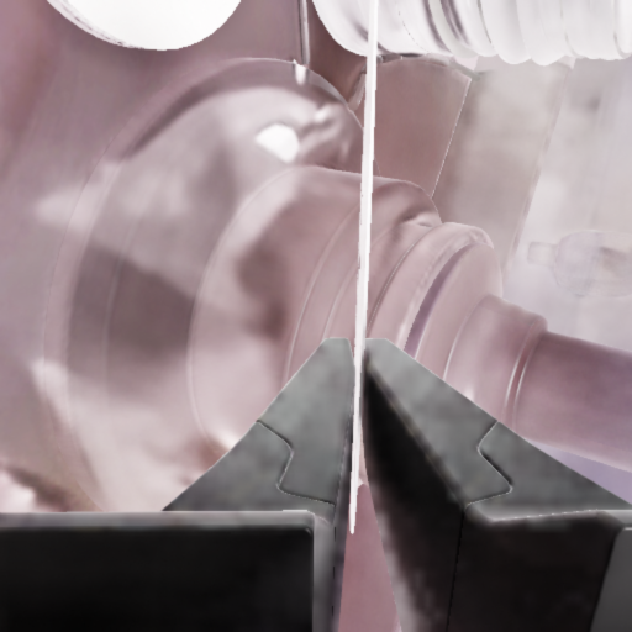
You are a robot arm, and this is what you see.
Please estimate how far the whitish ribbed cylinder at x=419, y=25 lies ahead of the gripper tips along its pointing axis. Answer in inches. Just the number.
10.8
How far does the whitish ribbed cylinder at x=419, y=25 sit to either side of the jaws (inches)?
right: 2.1
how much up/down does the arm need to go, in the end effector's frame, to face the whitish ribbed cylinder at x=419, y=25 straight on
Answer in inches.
up: 1.5
